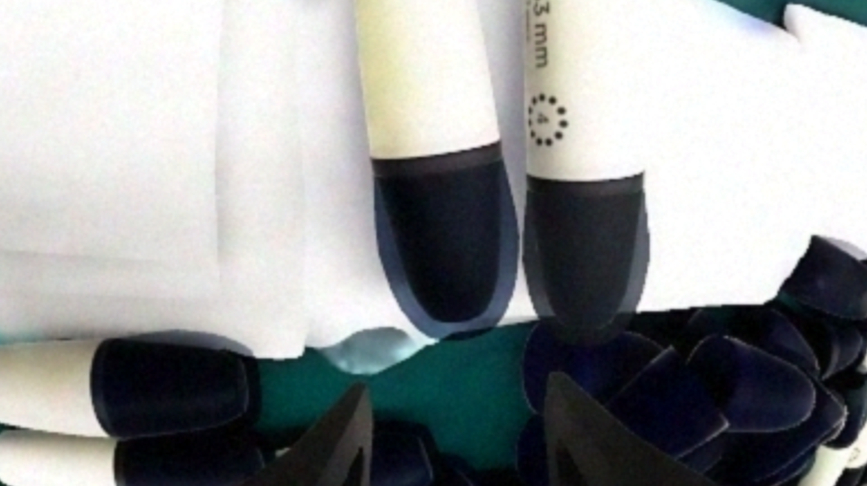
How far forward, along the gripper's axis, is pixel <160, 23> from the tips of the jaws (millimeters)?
56 millimeters in the pointing direction.

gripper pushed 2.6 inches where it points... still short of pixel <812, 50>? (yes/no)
yes

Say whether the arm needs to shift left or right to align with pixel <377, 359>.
Left for pixel <377, 359>.

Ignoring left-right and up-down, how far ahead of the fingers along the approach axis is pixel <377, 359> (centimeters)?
Roughly 5.8 centimeters.

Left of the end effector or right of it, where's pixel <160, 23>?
Pretty sure it's left.

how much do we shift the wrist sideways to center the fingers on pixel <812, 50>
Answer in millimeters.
Close to 165 millimeters right.

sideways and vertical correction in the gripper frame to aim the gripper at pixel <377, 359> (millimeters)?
You'd move 27 millimeters left and 38 millimeters down.

